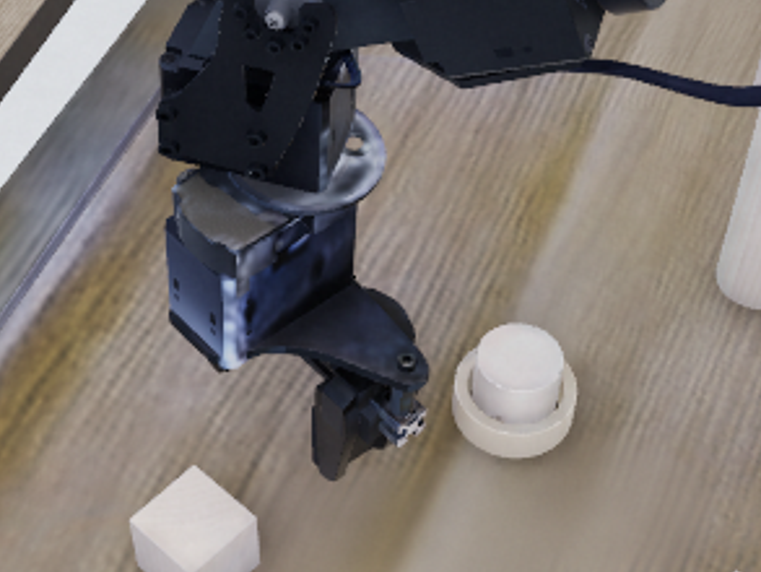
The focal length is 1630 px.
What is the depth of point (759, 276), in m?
0.581
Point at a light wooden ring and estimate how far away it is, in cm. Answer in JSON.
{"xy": [492, 435], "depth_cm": 55.6}
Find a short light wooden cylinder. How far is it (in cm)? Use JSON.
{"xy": [512, 354], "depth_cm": 55.2}
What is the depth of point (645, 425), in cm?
56.8
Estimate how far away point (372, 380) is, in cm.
44.9
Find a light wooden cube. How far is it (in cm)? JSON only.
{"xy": [203, 549], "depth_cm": 51.5}
